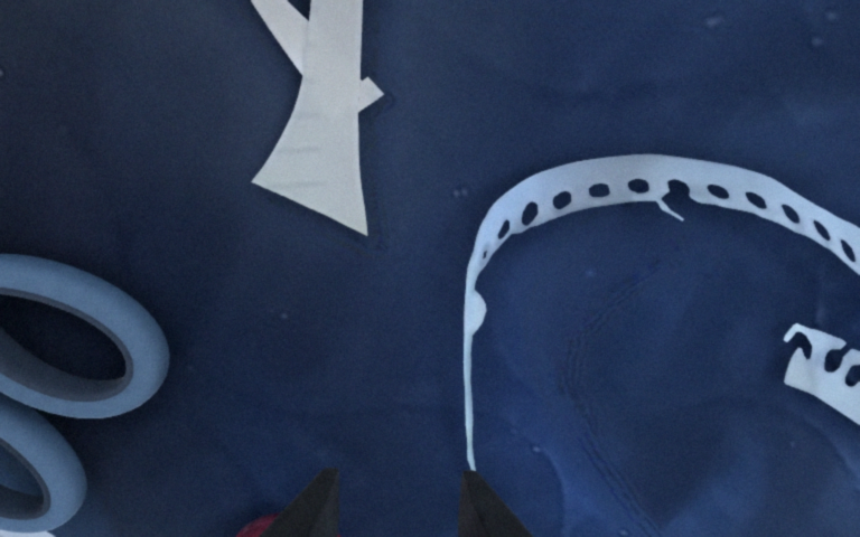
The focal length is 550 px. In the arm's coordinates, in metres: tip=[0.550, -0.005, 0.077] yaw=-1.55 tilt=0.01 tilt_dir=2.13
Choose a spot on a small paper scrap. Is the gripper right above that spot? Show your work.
Small paper scrap: at (282, 12)
Going straight down, the gripper lands at: (405, 380)
Error right in the image ≈ -0.029 m
Error up in the image ≈ 0.092 m
Image right, in the arm's axes = (cos(yaw), sin(yaw)) = (cos(-1.55), sin(-1.55)) = (0.021, -1.000)
Image up, in the arm's axes = (-sin(yaw), cos(yaw)) = (1.000, 0.021)
Move = error right × image right + error up × image up = -0.029 × (0.021, -1.000) + 0.092 × (1.000, 0.021) = (0.091, 0.031) m
Target = tip + move = (0.550, -0.005) + (0.091, 0.031) = (0.641, 0.026) m
Length of the move = √(0.091² + 0.031²) = 0.096 m
Lined up (within 0.02 m)? 0.096 ≥ 0.02, so no
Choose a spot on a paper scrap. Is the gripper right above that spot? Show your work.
Paper scrap: at (325, 143)
Going straight down, the gripper lands at: (405, 380)
Error right in the image ≈ -0.021 m
Error up in the image ≈ 0.064 m
Image right, in the arm's axes = (cos(yaw), sin(yaw)) = (cos(-1.55), sin(-1.55)) = (0.021, -1.000)
Image up, in the arm's axes = (-sin(yaw), cos(yaw)) = (1.000, 0.021)
Move = error right × image right + error up × image up = -0.021 × (0.021, -1.000) + 0.064 × (1.000, 0.021) = (0.064, 0.022) m
Target = tip + move = (0.550, -0.005) + (0.064, 0.022) = (0.614, 0.017) m
Length of the move = √(0.064² + 0.022²) = 0.068 m
Lined up (within 0.02 m)? 0.068 ≥ 0.02, so no
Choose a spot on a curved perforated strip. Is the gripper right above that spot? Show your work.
Curved perforated strip: at (486, 237)
Going straight down, the gripper lands at: (405, 380)
Error right in the image ≈ 0.018 m
Error up in the image ≈ 0.046 m
Image right, in the arm's axes = (cos(yaw), sin(yaw)) = (cos(-1.55), sin(-1.55)) = (0.021, -1.000)
Image up, in the arm's axes = (-sin(yaw), cos(yaw)) = (1.000, 0.021)
Move = error right × image right + error up × image up = 0.018 × (0.021, -1.000) + 0.046 × (1.000, 0.021) = (0.046, -0.017) m
Target = tip + move = (0.550, -0.005) + (0.046, -0.017) = (0.596, -0.022) m
Length of the move = √(0.046² + (-0.017)²) = 0.049 m
Lined up (within 0.02 m)? 0.049 ≥ 0.02, so no
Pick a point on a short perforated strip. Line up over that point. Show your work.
Short perforated strip: at (811, 370)
Going straight down, the gripper lands at: (405, 380)
Error right in the image ≈ 0.110 m
Error up in the image ≈ 0.010 m
Image right, in the arm's axes = (cos(yaw), sin(yaw)) = (cos(-1.55), sin(-1.55)) = (0.021, -1.000)
Image up, in the arm's axes = (-sin(yaw), cos(yaw)) = (1.000, 0.021)
Move = error right × image right + error up × image up = 0.110 × (0.021, -1.000) + 0.010 × (1.000, 0.021) = (0.012, -0.110) m
Target = tip + move = (0.550, -0.005) + (0.012, -0.110) = (0.562, -0.115) m
Length of the move = √(0.012² + (-0.110)²) = 0.111 m
Already lined up (within 0.02 m)? 0.111 ≥ 0.02, so no
